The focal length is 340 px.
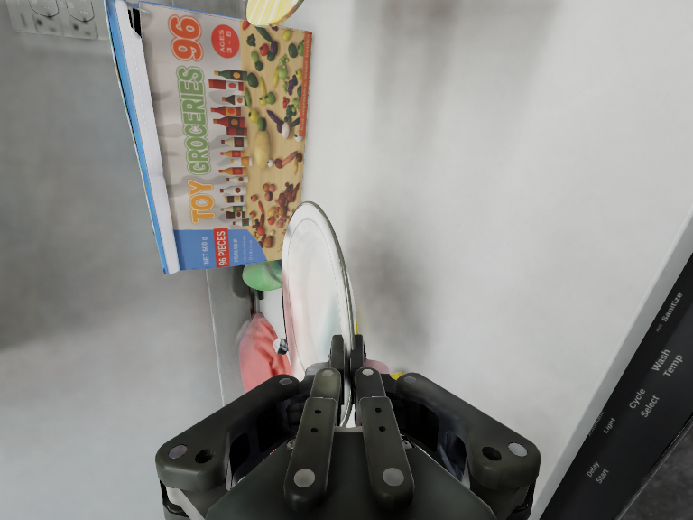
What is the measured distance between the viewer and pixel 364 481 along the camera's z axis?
10.3 cm

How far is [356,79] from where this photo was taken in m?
0.300

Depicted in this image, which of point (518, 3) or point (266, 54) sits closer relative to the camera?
point (518, 3)

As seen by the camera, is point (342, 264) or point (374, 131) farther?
point (374, 131)

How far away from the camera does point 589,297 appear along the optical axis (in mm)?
162

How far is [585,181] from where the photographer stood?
15.6 centimetres

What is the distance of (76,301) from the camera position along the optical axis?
1.986 ft

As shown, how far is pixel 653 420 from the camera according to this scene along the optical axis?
0.201 meters

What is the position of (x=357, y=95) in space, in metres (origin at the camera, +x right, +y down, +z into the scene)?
(0.010, -0.148, 0.302)

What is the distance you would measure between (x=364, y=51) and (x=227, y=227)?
255mm

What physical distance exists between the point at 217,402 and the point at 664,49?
967mm

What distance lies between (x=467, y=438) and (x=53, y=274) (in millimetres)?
706

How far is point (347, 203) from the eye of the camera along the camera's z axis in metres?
0.349

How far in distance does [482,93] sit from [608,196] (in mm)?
90

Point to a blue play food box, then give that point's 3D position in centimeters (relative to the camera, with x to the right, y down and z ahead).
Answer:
(235, 149), at (-12.5, -12.5, 37.9)

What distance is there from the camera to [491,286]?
21.0 centimetres

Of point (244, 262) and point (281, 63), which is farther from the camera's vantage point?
point (244, 262)

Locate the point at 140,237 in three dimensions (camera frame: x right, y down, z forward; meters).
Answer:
(-0.376, -0.040, 0.614)
